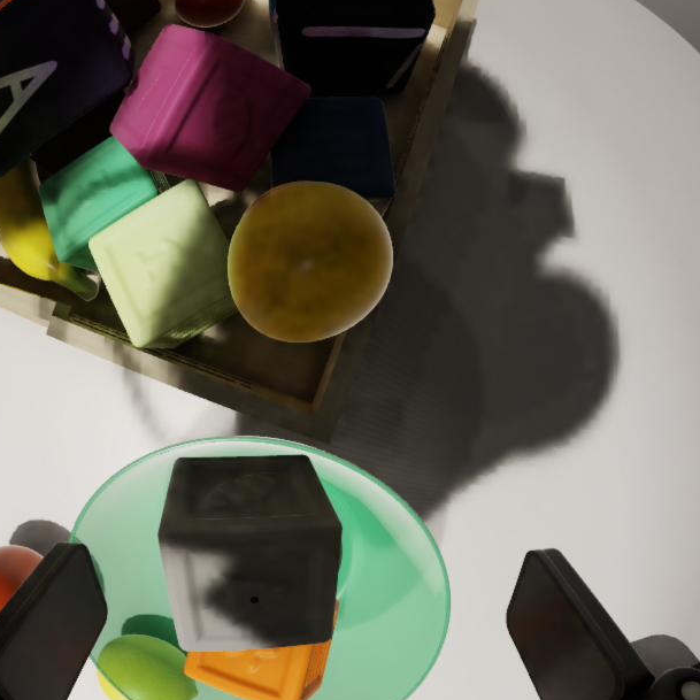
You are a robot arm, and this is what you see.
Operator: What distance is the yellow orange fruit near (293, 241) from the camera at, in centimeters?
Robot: Depth: 11.7 cm.
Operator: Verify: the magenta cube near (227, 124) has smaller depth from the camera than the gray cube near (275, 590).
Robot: nope
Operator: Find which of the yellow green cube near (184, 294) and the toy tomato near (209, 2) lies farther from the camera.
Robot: The farther one is the toy tomato.
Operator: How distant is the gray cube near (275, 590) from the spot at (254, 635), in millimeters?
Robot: approx 23 mm
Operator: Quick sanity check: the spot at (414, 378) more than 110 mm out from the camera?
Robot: yep
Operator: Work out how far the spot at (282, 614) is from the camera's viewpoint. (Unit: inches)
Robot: It's about 4.5 in away.
